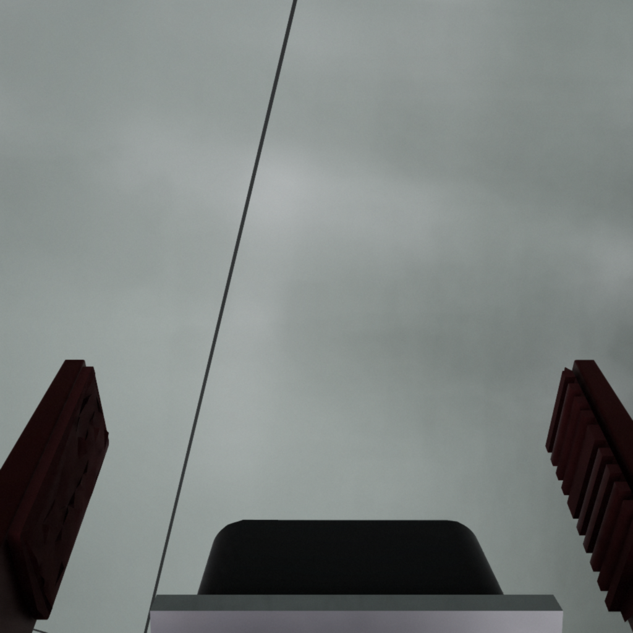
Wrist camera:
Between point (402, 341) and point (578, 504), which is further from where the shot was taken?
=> point (402, 341)
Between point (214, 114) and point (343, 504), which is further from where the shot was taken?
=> point (343, 504)
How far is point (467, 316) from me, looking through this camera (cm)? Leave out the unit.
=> 50.2
